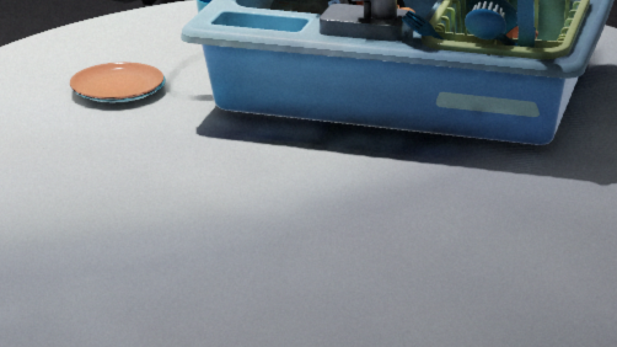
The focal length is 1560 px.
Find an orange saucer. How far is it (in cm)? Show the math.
Position in the image: (106, 83)
Edges: (70, 85), (163, 76)
Apparent size = sqrt((163 - 70)**2 + (85 - 76)**2) = 93 px
Physical size ~ 9.7 cm
Depth = focal length * physical size / apparent size = 1560 * 9.7 / 93 = 162.7 cm
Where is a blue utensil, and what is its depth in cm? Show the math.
Position in the image: (494, 25)
Edges: (489, 39), (498, 5)
Apparent size = sqrt((498 - 489)**2 + (39 - 5)**2) = 35 px
Physical size ~ 3.3 cm
Depth = focal length * physical size / apparent size = 1560 * 3.3 / 35 = 147.1 cm
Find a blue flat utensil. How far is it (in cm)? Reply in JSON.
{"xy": [524, 12], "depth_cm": 142.7}
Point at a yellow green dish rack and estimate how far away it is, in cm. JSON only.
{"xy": [541, 51], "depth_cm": 142.9}
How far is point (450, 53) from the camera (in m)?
1.446
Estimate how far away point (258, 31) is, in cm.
150.9
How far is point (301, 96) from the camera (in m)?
1.529
